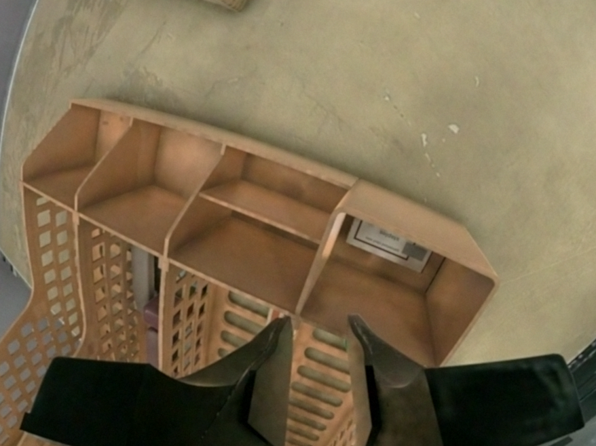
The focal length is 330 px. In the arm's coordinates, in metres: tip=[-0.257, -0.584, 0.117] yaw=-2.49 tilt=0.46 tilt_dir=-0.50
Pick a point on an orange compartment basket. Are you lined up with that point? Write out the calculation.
Orange compartment basket: pixel (107, 173)
Going straight down, the gripper lands at: (346, 234)
Error right in the picture ≈ -0.154 m
Error up in the picture ≈ 0.065 m
Picture right, in the arm's axes = (cos(yaw), sin(yaw)) = (cos(-2.49), sin(-2.49)) = (-0.795, -0.606)
Picture up, in the arm's axes = (-sin(yaw), cos(yaw)) = (0.606, -0.795)
Move = error right * picture right + error up * picture up = -0.154 * (-0.795, -0.606) + 0.065 * (0.606, -0.795) = (0.162, 0.042) m
New position = tip + move = (-0.257, -0.584) + (0.162, 0.042) = (-0.095, -0.542) m
Length of the move = sqrt(0.162^2 + 0.042^2) = 0.167 m
Lined up (within 0.02 m)? 0.167 >= 0.02, so no
